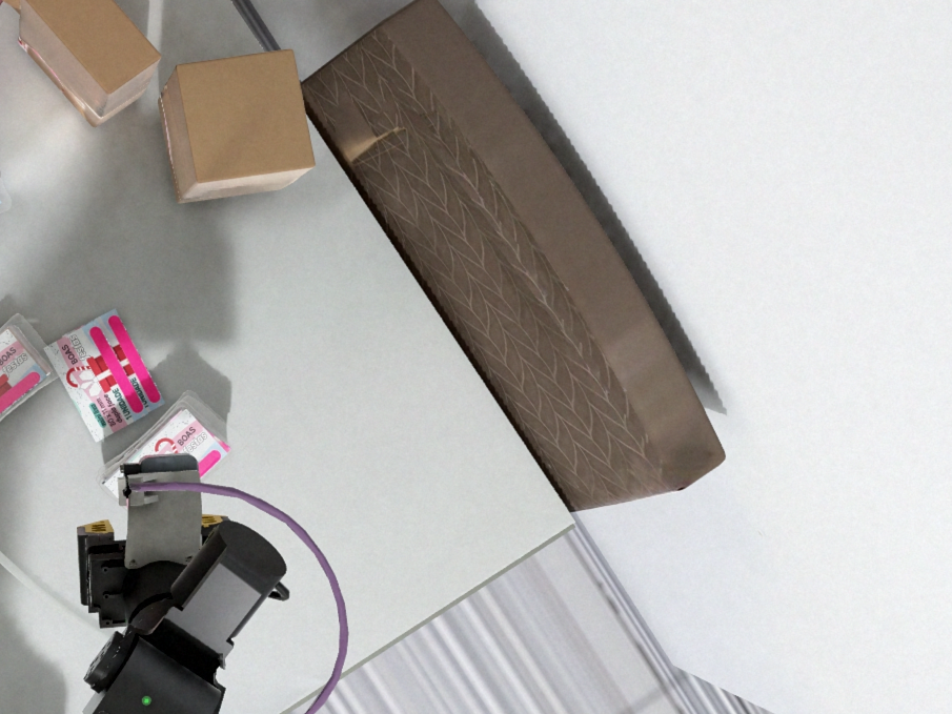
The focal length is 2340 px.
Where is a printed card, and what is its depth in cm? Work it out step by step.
Location: (89, 366)
Edges: (69, 333), (122, 427)
Apparent size = √((122 - 69)² + (427 - 333)²) = 108 px
Actual size ≈ 9.0 cm
Distance = focal length × actual size / apparent size = 2340 × 9.0 / 108 = 195.0 cm
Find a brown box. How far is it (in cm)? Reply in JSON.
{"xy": [78, 58], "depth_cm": 170.2}
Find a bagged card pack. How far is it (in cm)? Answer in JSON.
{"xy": [7, 351], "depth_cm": 190.0}
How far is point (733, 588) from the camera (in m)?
2.283
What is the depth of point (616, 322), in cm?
182.3
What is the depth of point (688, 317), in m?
1.840
